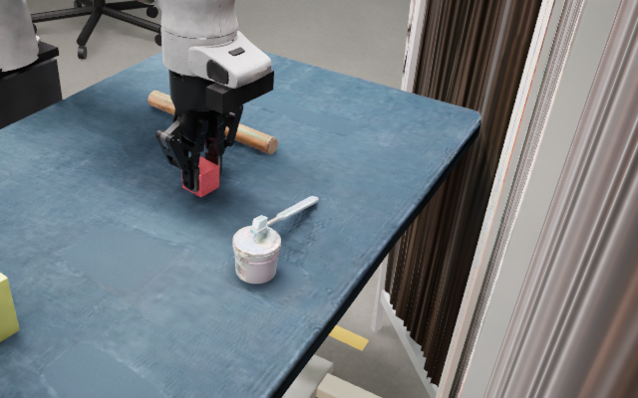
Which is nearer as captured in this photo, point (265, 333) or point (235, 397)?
point (235, 397)

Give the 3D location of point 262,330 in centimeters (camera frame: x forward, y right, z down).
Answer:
(71.6, -5.9, 13.7)

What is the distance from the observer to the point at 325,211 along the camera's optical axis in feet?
2.97

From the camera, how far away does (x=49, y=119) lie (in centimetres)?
104.7

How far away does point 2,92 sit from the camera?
115.4 centimetres

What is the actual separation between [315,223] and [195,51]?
26.3 centimetres

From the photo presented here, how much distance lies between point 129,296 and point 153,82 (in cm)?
54.2

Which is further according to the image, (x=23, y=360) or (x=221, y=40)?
(x=221, y=40)

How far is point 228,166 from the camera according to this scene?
0.98m

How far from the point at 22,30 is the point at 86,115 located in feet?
0.76

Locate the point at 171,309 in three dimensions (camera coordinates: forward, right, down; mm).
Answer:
(731, -156, 118)

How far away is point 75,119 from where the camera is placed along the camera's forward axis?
3.455ft

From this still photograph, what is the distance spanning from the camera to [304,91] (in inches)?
47.32

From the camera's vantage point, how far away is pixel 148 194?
2.966 ft

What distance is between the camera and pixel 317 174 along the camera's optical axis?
0.98 m

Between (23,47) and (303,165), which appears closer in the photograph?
(303,165)

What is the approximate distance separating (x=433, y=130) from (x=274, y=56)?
0.38m

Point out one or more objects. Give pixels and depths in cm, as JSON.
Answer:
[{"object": "long-handled brush", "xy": [263, 225], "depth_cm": 76.5}, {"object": "wooden stick", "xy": [250, 139], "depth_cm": 101.0}, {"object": "pinkish-red cube", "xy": [212, 182], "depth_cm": 91.6}, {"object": "lidded jar", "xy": [254, 271], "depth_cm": 76.2}]
